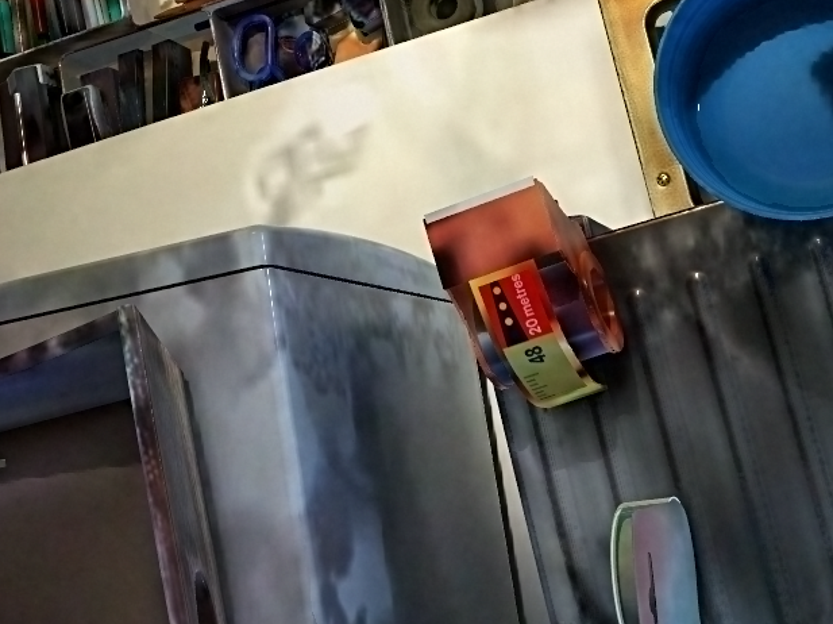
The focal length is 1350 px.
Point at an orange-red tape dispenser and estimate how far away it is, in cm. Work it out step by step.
Position in the image: (470, 250)
Edge pixels: (491, 190), (568, 400)
Span in the image = √((568 − 491)² + (400 − 190)²) = 224 px
Real span ≈ 10.1 cm
Distance from the camera = focal length × real span / span in the image = 1350 × 10.1 / 224 = 60.9 cm
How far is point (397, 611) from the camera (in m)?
0.67
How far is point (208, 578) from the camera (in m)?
0.57
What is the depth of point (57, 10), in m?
1.20
